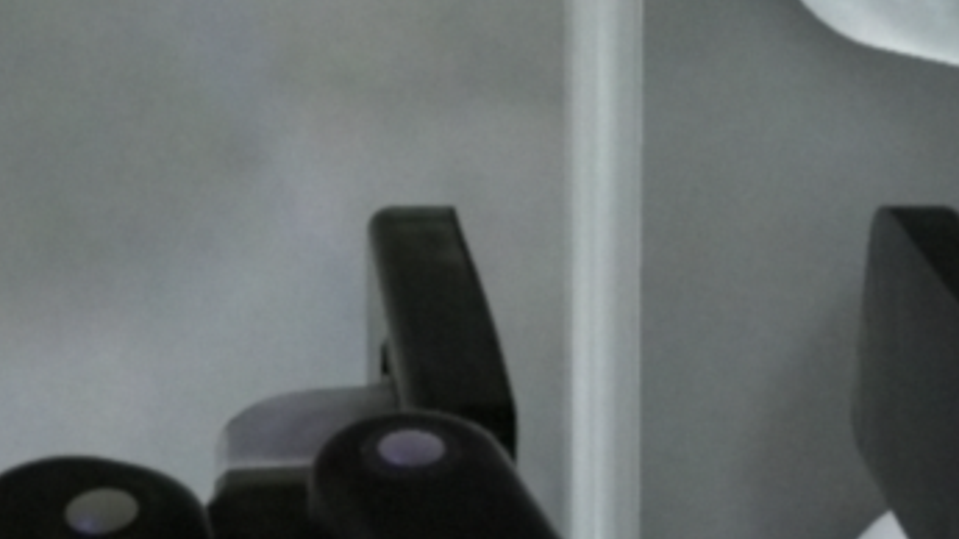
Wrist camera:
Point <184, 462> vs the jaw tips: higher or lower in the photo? In the photo, point <184, 462> appears lower than the jaw tips.
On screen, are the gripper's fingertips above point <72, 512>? Yes.
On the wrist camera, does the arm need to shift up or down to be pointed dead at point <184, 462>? Down, in the image.
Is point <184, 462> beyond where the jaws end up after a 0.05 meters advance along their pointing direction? No.
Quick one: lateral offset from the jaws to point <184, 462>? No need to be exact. 0.04 meters to the left.
